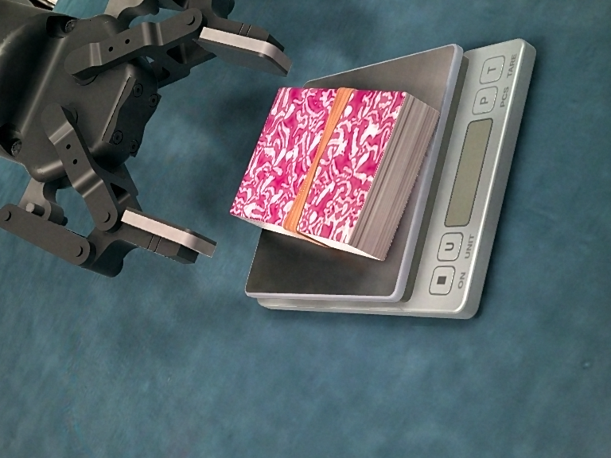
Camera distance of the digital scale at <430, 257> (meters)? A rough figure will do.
0.36 m
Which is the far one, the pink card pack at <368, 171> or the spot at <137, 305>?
The spot at <137, 305>
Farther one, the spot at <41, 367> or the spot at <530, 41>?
The spot at <41, 367>
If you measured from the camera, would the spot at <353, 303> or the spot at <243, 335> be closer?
The spot at <353, 303>
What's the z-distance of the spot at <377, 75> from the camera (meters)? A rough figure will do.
0.41 m
